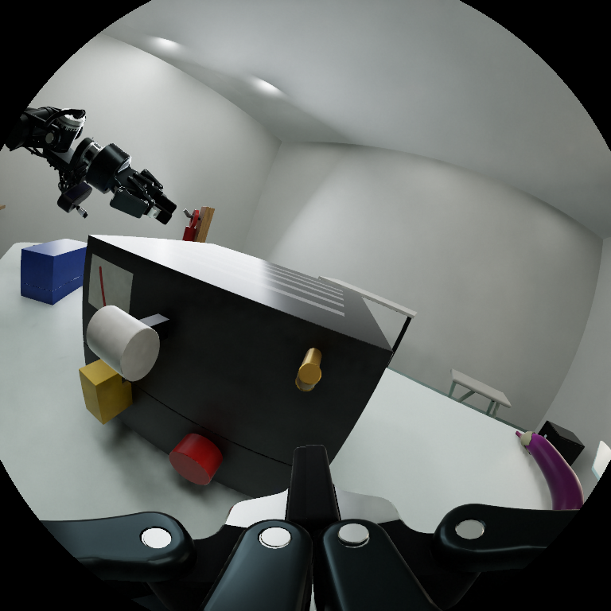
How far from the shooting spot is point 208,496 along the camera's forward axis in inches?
4.07

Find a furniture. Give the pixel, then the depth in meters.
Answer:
(462, 377), 1.447 meters

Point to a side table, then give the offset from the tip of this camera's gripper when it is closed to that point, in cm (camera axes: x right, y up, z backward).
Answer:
[390,305], offset (62.2, 5.3, -159.3)

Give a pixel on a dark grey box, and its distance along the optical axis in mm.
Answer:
(210,370), 97 mm

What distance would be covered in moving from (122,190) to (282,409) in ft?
1.163

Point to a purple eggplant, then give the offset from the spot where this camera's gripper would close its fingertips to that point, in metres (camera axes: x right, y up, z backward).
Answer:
[531,439], offset (0.348, -0.151, -0.132)

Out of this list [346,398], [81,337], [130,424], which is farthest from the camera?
[81,337]

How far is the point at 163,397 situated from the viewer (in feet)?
0.347

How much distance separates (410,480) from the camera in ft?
0.517

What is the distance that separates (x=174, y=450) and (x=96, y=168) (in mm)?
385

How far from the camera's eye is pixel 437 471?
0.562 ft

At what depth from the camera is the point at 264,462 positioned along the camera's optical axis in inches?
4.05

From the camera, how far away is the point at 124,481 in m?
0.083

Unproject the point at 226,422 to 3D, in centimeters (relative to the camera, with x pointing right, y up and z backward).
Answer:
(-3.9, -5.7, -10.1)

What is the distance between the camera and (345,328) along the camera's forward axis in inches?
3.63

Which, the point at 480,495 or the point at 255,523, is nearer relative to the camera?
the point at 255,523

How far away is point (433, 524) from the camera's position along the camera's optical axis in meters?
0.107

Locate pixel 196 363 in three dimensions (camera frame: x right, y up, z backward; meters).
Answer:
(-0.050, -0.027, -0.097)

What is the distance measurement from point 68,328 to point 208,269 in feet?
0.780

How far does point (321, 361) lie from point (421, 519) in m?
0.170

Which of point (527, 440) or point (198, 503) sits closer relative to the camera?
point (198, 503)
